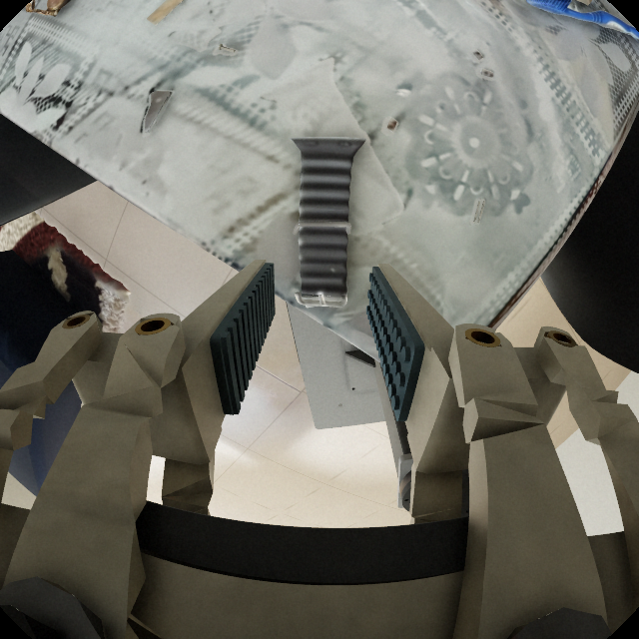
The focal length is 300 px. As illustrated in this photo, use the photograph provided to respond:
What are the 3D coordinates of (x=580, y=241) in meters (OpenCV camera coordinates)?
(0.518, -0.156, 0.412)

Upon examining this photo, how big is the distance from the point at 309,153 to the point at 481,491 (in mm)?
137

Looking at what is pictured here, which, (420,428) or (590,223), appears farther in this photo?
(590,223)

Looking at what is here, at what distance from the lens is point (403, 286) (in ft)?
0.255

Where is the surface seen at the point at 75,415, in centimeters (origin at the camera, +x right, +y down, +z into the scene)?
(-140.5, 55.5, 123.4)

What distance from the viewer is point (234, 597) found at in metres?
0.014

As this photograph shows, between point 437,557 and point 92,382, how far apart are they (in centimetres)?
5.5

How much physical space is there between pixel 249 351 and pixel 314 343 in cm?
66.9

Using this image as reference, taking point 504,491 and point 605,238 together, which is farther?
point 605,238

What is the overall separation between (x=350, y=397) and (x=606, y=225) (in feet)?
2.565

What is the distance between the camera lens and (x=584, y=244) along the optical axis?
40.7 cm

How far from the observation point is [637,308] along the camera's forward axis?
0.294 m

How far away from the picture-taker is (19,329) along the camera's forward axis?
67.3 cm

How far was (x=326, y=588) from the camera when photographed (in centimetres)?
1.5

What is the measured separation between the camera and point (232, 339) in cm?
5.6

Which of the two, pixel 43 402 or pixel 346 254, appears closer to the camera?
pixel 43 402

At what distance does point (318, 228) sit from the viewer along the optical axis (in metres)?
0.135

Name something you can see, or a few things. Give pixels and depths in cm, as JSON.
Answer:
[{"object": "ribbed watch strap", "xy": [326, 167], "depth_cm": 12.3}, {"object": "small tapered shard", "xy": [162, 96], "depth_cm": 10.6}]
